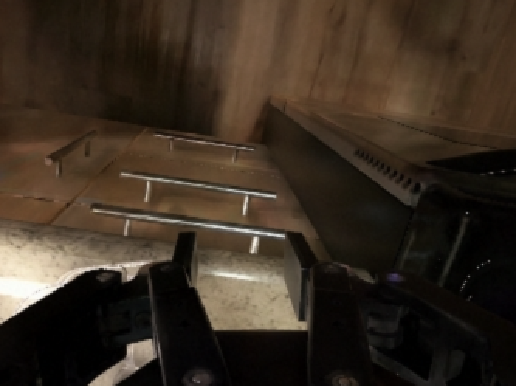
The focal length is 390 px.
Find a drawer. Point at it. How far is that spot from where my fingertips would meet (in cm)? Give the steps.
Where the fingertips would meet: pixel (239, 252), depth ≈ 17.1 cm
Drawer: pixel (168, 149), depth ≈ 81.2 cm
Forward = object depth - fingertip depth = 81.2 - 17.1 = 64.1 cm
Right of the fingertips ≈ -11.5 cm
Down from the fingertips ≈ -14.1 cm
Distance = sqrt(forward^2 + right^2 + down^2) = sqrt(64.1^2 + (-11.5)^2 + (-14.1)^2) = 66.6 cm
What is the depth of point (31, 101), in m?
1.098
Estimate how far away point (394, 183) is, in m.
0.321
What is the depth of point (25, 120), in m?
0.857
